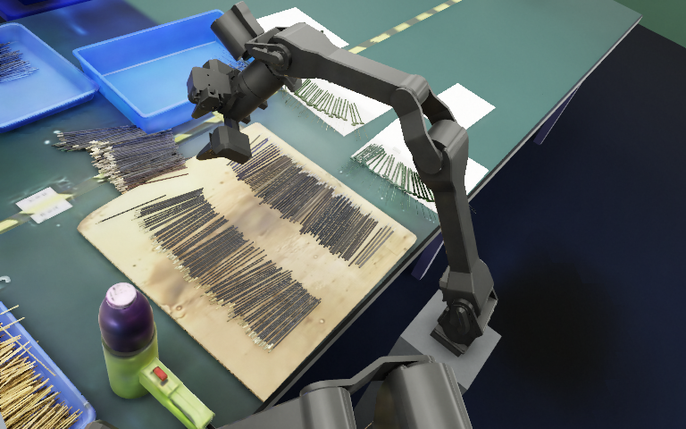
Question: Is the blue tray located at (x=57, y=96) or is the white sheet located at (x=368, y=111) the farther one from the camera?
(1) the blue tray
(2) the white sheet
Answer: 2

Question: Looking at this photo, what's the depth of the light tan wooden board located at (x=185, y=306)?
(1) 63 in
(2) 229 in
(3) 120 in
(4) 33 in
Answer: 4

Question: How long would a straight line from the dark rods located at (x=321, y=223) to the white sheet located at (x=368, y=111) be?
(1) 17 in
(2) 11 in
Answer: 1

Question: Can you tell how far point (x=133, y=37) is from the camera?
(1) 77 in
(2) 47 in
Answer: 2

